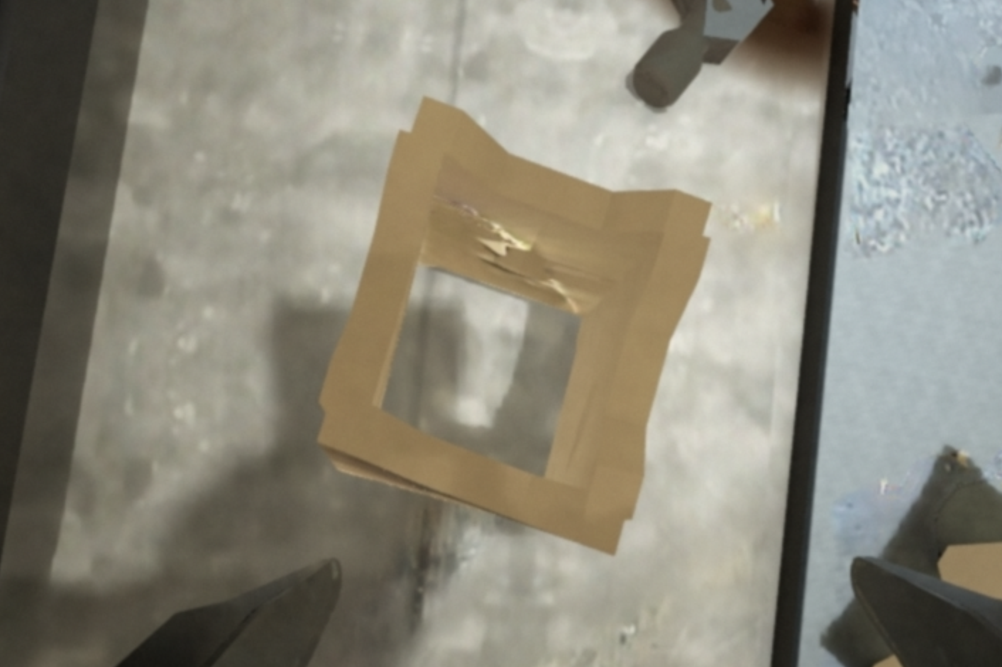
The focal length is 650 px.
To fit around the wooden box located at (530, 226), the fingers should spread 3.1 inches.
The camera is separated from the wooden box located at (530, 226) by 7.4 inches.
